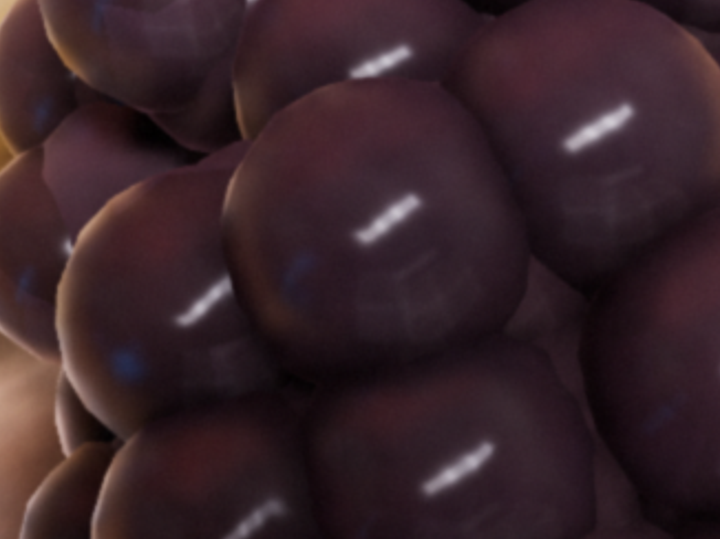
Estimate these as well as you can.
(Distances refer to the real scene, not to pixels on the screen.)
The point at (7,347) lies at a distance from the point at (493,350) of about 7 cm.
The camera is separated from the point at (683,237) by 9 cm.
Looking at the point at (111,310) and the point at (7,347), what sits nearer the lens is the point at (111,310).
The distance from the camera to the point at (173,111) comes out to 12 cm.
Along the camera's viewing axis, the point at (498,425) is 9 cm out.
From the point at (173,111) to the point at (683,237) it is 4 cm.
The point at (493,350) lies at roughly 9 cm from the camera.
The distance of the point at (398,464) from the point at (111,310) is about 2 cm.
